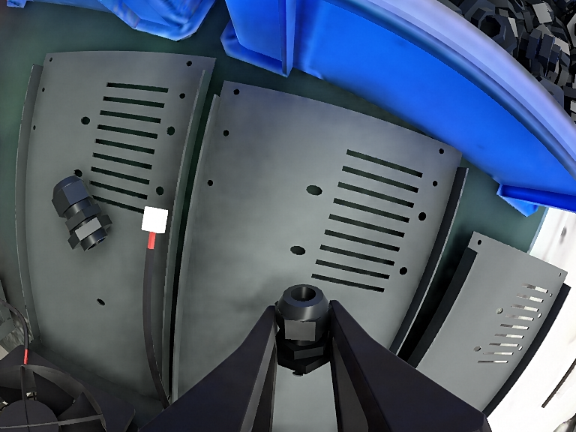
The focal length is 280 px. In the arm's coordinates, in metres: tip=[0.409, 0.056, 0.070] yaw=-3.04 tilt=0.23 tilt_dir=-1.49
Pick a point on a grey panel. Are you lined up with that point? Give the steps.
Grey panel: at (214, 309)
Going straight down, the gripper lands at: (301, 294)
Gap right in the picture ≈ -0.042 m
Gap up in the picture ≈ -0.009 m
Picture right, in the arm's axes = (cos(yaw), sin(yaw)) = (cos(-3.04), sin(-3.04)) = (-0.995, -0.101)
Picture up, in the arm's axes = (-sin(yaw), cos(yaw)) = (0.101, -0.995)
Move = gap right * picture right + gap up * picture up = -0.042 * (-0.995, -0.101) + (-0.009) * (0.101, -0.995) = (0.041, 0.013) m
New position = tip + move = (0.409, 0.056) + (0.041, 0.013) = (0.450, 0.069) m
Length of the move = sqrt(0.041^2 + 0.013^2) = 0.043 m
Lined up (within 0.02 m)? 0.043 >= 0.02, so no
